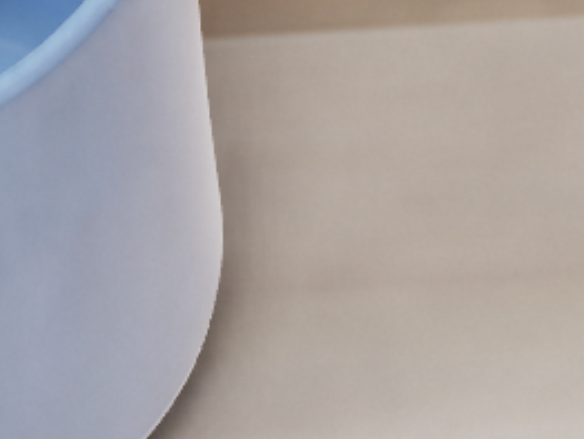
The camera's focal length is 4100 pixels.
Q1. From this vantage point, how far off is the spot at pixel [27, 237]?
[a] 12 centimeters
[b] 22 centimeters
[c] 41 centimeters
A1. c

Q2. From this vantage point, how far off is the spot at pixel [99, 424]?
[a] 46 centimeters
[b] 78 centimeters
A2. a

Q3. From this vantage point, how far off is the spot at pixel [30, 382]?
[a] 144 centimeters
[b] 261 centimeters
[c] 44 centimeters
[d] 80 centimeters
A3. c

Q4. From this vantage point, how far off is the spot at pixel [168, 161]?
[a] 24 centimeters
[b] 77 centimeters
[c] 43 centimeters
[d] 14 centimeters
A4. c

Q5. From this vantage point, how far off is the spot at pixel [39, 308]?
[a] 277 centimeters
[b] 149 centimeters
[c] 43 centimeters
[d] 80 centimeters
A5. c

Q6. From this vantage point, how far off is the spot at pixel [206, 288]?
[a] 69 centimeters
[b] 33 centimeters
[c] 47 centimeters
A6. c

Q7. Check whether the distance from the camera to the spot at pixel [47, 397] is below 20 centimeters.
[a] Yes
[b] No
A7. b

